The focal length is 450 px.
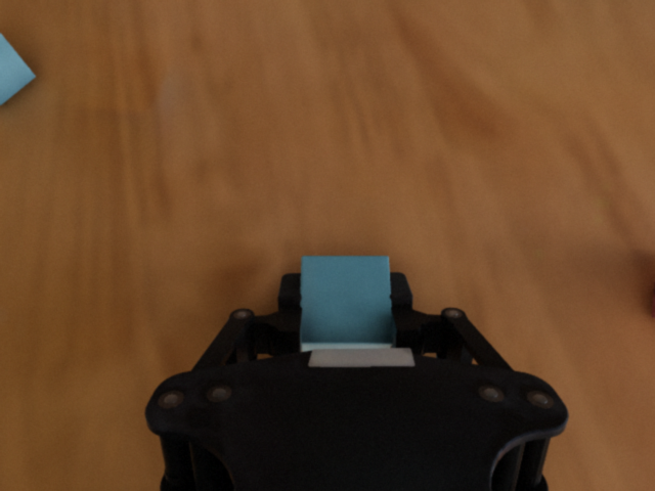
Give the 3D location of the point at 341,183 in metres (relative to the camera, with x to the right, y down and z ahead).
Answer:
(0.006, -0.028, 0.204)

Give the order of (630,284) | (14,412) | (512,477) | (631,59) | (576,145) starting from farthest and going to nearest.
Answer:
(631,59) > (576,145) > (630,284) > (14,412) > (512,477)

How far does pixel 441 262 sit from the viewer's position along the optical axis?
0.19 m

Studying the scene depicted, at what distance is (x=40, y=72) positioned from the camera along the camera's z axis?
0.23 meters

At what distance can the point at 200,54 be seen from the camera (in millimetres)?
233

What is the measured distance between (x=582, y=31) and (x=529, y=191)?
110mm

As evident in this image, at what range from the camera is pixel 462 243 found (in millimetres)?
193

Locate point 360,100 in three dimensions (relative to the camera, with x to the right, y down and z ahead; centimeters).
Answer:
(1.7, -7.2, 22.2)

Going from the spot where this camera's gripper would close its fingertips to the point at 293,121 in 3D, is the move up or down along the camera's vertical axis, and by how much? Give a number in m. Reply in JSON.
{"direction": "up", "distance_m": 0.080}

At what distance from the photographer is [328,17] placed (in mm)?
244

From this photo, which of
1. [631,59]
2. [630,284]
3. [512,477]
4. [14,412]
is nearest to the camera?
[512,477]

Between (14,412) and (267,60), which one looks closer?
(14,412)

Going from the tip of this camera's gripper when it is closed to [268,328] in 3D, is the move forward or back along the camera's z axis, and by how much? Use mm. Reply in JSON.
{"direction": "back", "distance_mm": 26}

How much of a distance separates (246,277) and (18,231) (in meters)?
0.10

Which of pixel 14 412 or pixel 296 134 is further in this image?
pixel 296 134

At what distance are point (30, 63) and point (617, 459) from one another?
1.039 feet

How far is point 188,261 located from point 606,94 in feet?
0.72

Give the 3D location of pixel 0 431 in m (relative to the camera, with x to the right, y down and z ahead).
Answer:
(-0.119, 0.068, 0.163)

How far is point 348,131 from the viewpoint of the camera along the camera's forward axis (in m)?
0.21

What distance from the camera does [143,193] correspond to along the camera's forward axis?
201 millimetres

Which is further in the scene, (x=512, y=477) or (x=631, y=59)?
(x=631, y=59)

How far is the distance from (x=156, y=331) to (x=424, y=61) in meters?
0.18

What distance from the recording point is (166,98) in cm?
22.2

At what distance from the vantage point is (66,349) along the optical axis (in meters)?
0.17

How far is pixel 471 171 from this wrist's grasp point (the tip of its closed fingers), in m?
0.09

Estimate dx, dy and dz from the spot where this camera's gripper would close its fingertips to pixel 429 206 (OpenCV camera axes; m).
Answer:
(0.040, -0.037, 0.038)

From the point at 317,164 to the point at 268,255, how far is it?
50 mm
